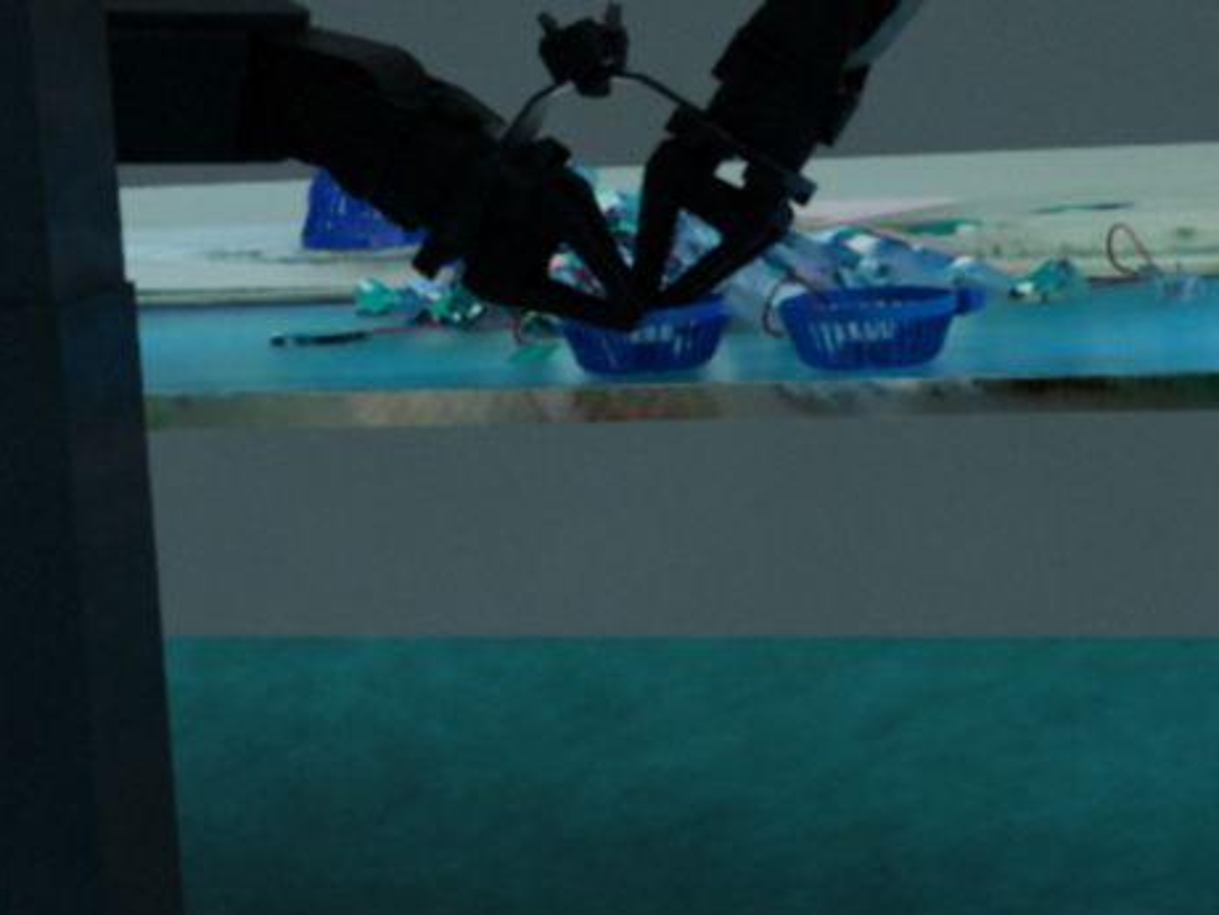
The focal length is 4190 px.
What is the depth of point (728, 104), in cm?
206.1
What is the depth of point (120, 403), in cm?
157.1
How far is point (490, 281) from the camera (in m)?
2.07
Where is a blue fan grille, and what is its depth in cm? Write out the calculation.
Pixel: (630, 363)
Opposite edges: (574, 352), (724, 326)
Size in the image = sqrt((724 - 574)^2 + (352 - 326)^2) = 152 px
True size ≈ 7.5 cm
Depth = focal length * true size / size in the image = 4190 * 7.5 / 152 = 206.7 cm
